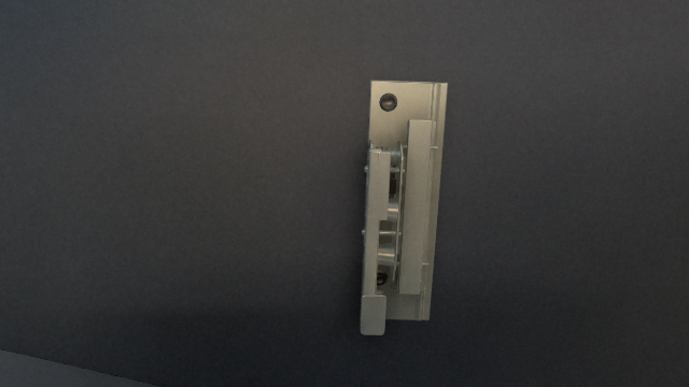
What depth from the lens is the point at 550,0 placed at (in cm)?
12.1

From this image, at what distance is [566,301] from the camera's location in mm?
141

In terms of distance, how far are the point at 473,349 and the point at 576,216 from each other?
0.07 m

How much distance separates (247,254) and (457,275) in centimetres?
9.0

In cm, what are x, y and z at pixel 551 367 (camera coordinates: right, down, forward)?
(9.4, 7.9, 14.6)

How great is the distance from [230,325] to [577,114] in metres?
0.17

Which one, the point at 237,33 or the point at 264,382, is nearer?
the point at 237,33

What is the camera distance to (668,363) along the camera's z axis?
0.478 ft

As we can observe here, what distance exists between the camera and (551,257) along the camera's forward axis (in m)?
0.14

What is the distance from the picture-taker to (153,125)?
0.12 metres

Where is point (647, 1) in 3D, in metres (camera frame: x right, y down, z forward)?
(0.115, -0.073, 0.121)

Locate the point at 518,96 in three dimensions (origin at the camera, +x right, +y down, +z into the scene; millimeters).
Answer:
(69, -39, 127)

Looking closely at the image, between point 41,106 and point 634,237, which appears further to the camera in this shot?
point 634,237

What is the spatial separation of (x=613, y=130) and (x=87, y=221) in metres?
0.21

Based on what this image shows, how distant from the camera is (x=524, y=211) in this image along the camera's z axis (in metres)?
0.13

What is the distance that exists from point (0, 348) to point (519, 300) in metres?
0.21

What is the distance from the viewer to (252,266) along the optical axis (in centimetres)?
13.4

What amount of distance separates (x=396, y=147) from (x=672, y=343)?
154mm

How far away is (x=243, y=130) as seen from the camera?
125 mm

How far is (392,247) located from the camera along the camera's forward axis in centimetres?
12.8
